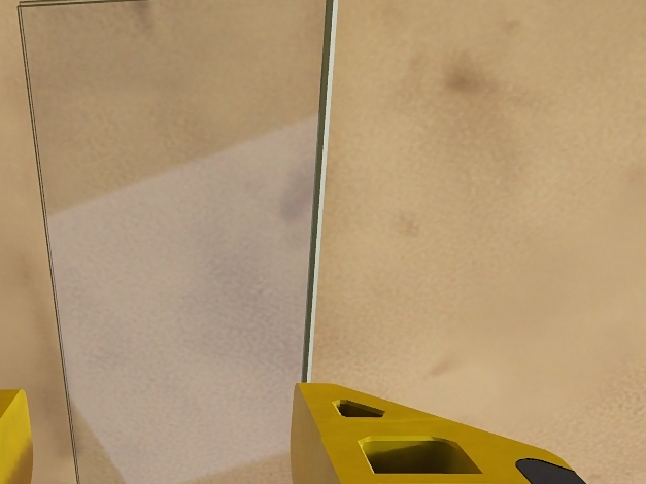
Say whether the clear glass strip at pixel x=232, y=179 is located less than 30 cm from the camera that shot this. yes
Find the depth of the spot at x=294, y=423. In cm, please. About 13.6 cm.
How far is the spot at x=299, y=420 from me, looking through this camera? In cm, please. The camera is 13.1 cm from the spot at x=299, y=420.
